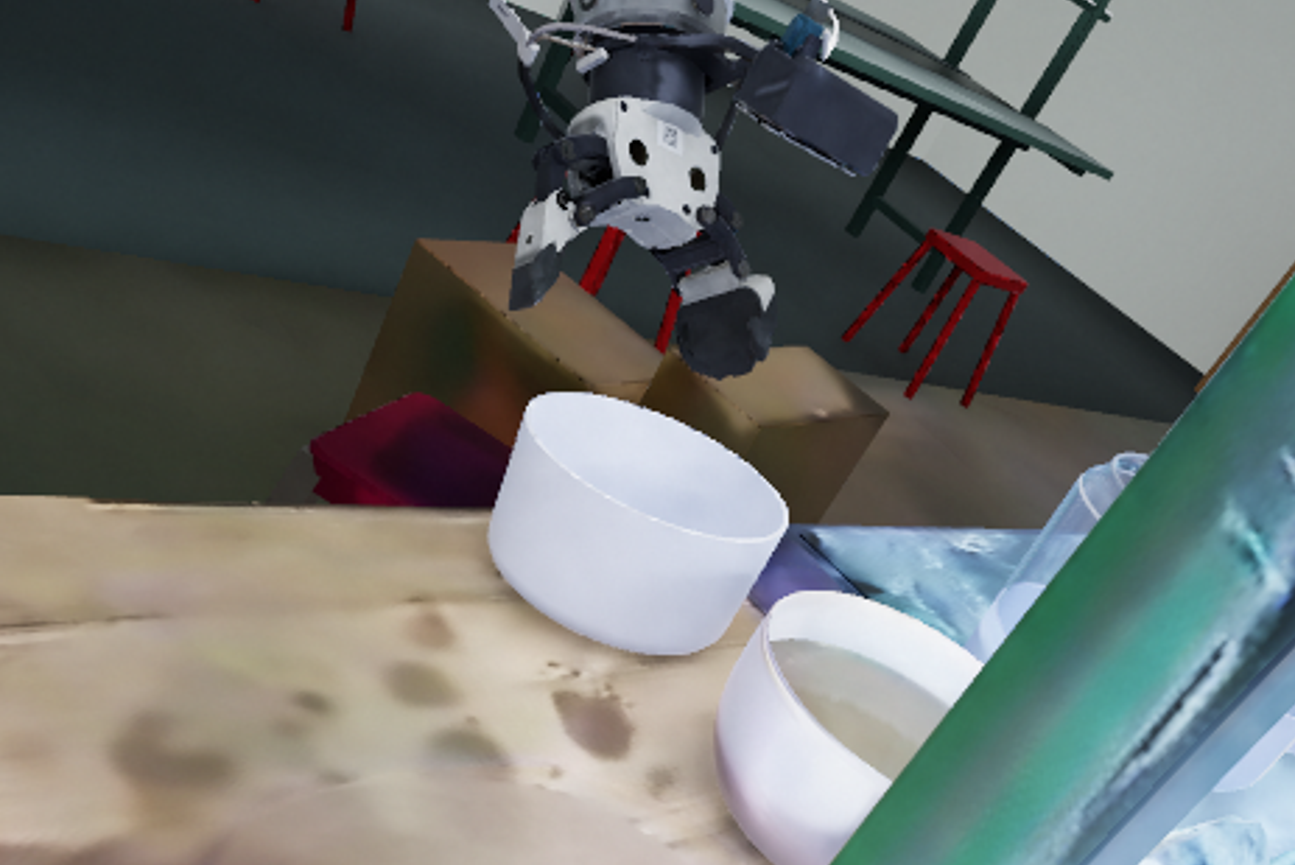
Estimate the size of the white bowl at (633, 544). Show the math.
Real size ≈ 14.7 cm
Edges: (508, 467), (749, 588)
Size in the image = sqrt((749 - 508)^2 + (588 - 467)^2) = 270 px
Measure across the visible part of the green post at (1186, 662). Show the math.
Real size ≈ 8.0 cm
Edges: (1073, 551), (1261, 736)
Size in the image = sqrt((1261 - 1073)^2 + (736 - 551)^2) = 264 px
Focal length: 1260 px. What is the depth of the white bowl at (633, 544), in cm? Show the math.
Distance = focal length * real size / size in the image = 1260 * 14.7 / 270 = 68.6 cm
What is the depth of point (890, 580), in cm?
95.8
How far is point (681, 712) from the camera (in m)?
0.666
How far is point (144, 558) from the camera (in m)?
0.580
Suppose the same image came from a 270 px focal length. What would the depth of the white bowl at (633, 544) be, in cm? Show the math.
Distance = focal length * real size / size in the image = 270 * 14.7 / 270 = 14.7 cm
